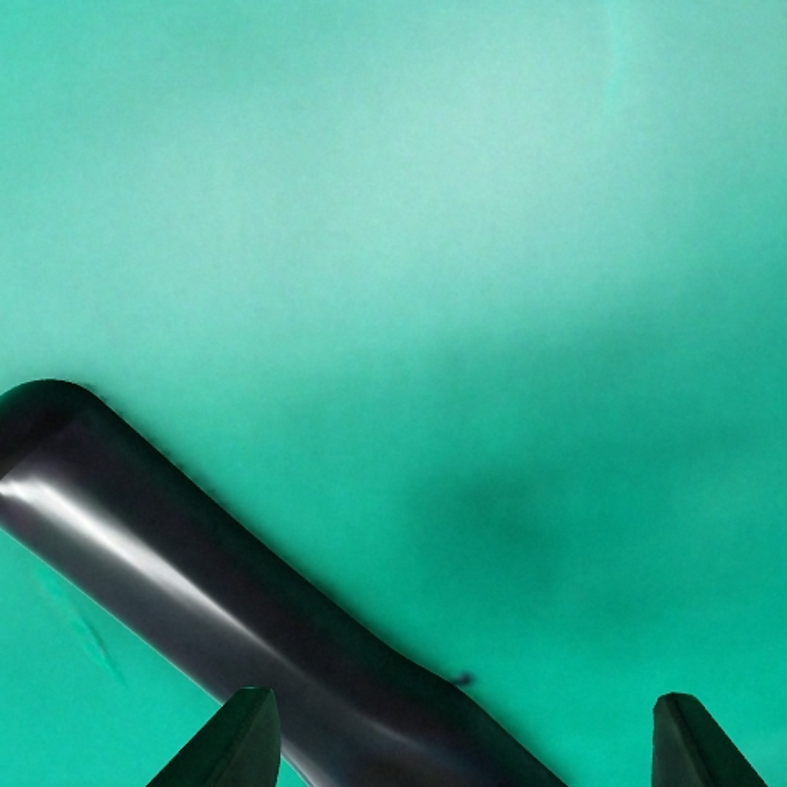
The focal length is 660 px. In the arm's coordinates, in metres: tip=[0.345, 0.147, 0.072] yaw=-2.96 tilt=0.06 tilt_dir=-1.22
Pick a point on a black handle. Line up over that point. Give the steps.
Black handle: pixel (38, 482)
Spot straight below the gripper: (472, 531)
Gap right in the image ≈ -0.078 m
Gap up in the image ≈ 0.018 m
Image right, in the arm's axes = (cos(yaw), sin(yaw)) = (cos(-2.96), sin(-2.96)) = (-0.984, -0.181)
Image up, in the arm's axes = (-sin(yaw), cos(yaw)) = (0.181, -0.984)
Move = gap right × image right + gap up × image up = -0.078 × (-0.984, -0.181) + 0.018 × (0.181, -0.984) = (0.080, -0.004) m
Goal = tip + move = (0.345, 0.147) + (0.080, -0.004) = (0.425, 0.143) m
Length of the move = √(0.080² + (-0.004)²) = 0.080 m
Lined up before the move (within 0.02 m)? 0.080 ≥ 0.02, so no
